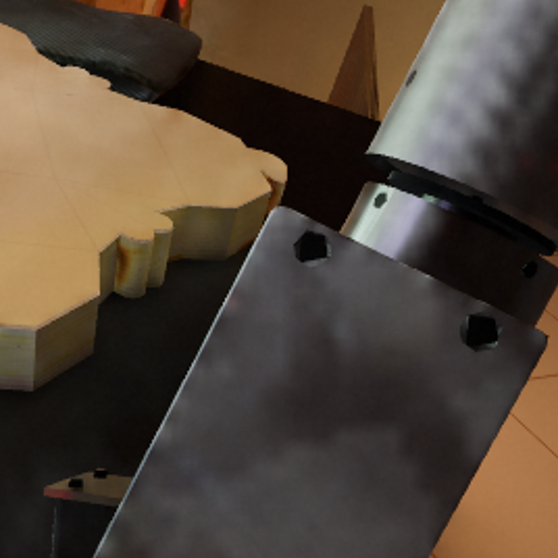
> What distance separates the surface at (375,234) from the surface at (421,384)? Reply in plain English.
My estimate is 6.5 cm.
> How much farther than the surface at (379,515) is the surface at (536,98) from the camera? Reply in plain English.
Around 4.9 cm, I think.
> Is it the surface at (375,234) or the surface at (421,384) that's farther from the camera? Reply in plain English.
My answer is the surface at (375,234).
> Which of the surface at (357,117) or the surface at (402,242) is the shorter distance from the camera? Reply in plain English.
The surface at (402,242).
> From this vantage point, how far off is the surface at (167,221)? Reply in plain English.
Looks like 46.1 cm.
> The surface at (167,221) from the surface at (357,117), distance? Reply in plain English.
It's about 40.2 cm.
